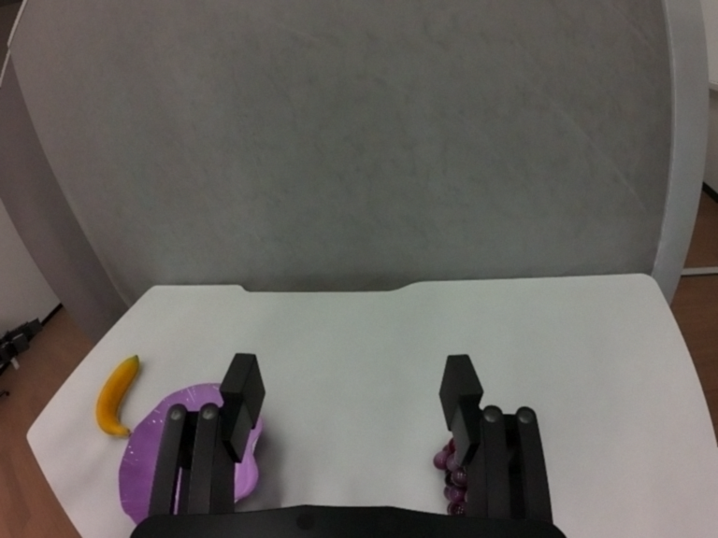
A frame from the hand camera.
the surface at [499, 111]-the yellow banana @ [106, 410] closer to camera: The surface at [499, 111]
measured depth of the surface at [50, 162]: 72.4 centimetres
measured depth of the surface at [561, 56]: 27.1 centimetres
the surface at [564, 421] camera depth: 26.5 centimetres
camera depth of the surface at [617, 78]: 25.5 centimetres
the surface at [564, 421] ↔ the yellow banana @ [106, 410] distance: 67.1 centimetres
